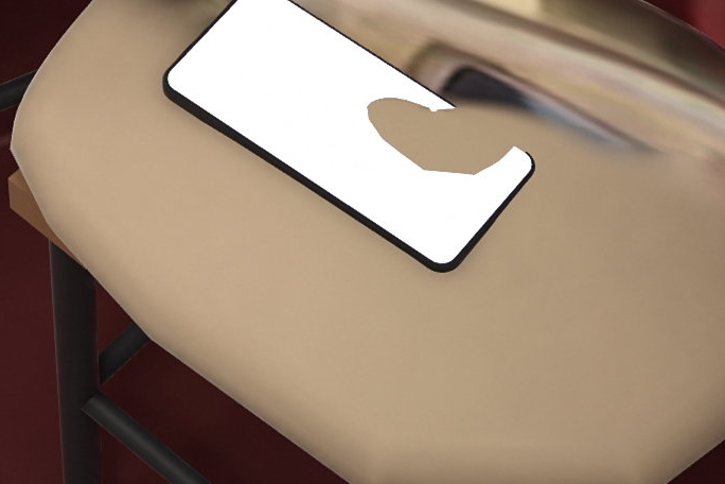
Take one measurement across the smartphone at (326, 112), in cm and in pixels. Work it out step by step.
True size ≈ 16.2 cm
Edge pixels: (202, 31), (494, 221)
Size in pixels = √((494 - 202)² + (221 - 31)²) = 348 px
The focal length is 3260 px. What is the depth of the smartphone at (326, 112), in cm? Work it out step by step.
Distance = focal length · true size / size in pixels = 3260 · 16.2 / 348 = 151.8 cm
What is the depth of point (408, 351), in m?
1.405
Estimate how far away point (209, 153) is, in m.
1.454
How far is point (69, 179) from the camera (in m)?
1.466
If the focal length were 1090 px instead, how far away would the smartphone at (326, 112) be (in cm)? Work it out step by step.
Distance = focal length · true size / size in pixels = 1090 · 16.2 / 348 = 50.7 cm
